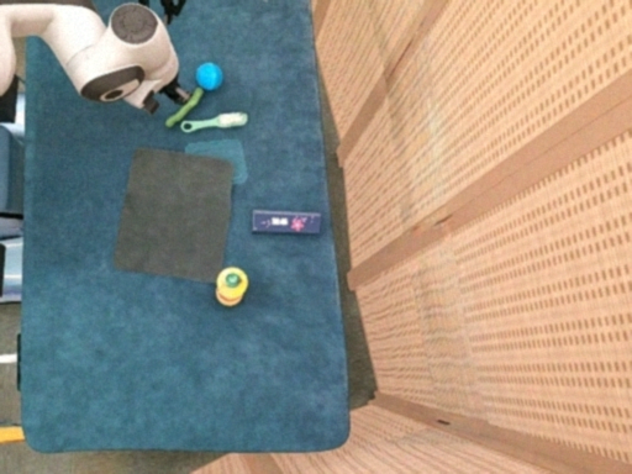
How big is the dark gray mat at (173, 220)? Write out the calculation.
Physical size ~ 29.5 cm
Opposite edges: (165, 276), (184, 153)
Size in the image = sqrt((184 - 165)**2 + (276 - 153)**2) = 124 px
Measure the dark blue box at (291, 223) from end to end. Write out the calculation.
Physical size ~ 16.3 cm
Opposite edges: (252, 221), (320, 225)
Size in the image = sqrt((320 - 252)**2 + (225 - 221)**2) = 68 px
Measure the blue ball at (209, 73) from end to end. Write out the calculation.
Physical size ~ 6.2 cm
Opposite edges: (209, 63), (209, 90)
Size in the image = 90 - 63 = 27 px
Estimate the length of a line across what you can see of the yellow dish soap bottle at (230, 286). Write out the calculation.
Physical size ~ 5.8 cm
Opposite edges: (217, 286), (246, 286)
Size in the image = 246 - 217 = 29 px
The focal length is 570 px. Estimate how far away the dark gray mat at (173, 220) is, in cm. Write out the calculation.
Distance = focal length * physical size / size in the image = 570 * 29.5 / 124 = 135.6 cm
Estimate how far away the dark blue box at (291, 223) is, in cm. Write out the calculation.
Distance = focal length * physical size / size in the image = 570 * 16.3 / 68 = 136.6 cm
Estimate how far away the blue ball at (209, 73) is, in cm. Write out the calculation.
Distance = focal length * physical size / size in the image = 570 * 6.2 / 27 = 130.9 cm
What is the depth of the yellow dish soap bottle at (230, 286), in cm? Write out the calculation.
Distance = focal length * physical size / size in the image = 570 * 5.8 / 29 = 114.0 cm
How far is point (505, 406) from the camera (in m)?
1.116
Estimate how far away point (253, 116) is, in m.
1.431
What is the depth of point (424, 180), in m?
1.395
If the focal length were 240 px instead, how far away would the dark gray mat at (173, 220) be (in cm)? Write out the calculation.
Distance = focal length * physical size / size in the image = 240 * 29.5 / 124 = 57.1 cm
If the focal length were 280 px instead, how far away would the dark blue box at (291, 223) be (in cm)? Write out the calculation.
Distance = focal length * physical size / size in the image = 280 * 16.3 / 68 = 67.1 cm
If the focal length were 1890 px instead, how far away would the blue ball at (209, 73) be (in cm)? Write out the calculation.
Distance = focal length * physical size / size in the image = 1890 * 6.2 / 27 = 434.0 cm
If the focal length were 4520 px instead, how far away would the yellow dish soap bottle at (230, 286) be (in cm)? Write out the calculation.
Distance = focal length * physical size / size in the image = 4520 * 5.8 / 29 = 904.0 cm
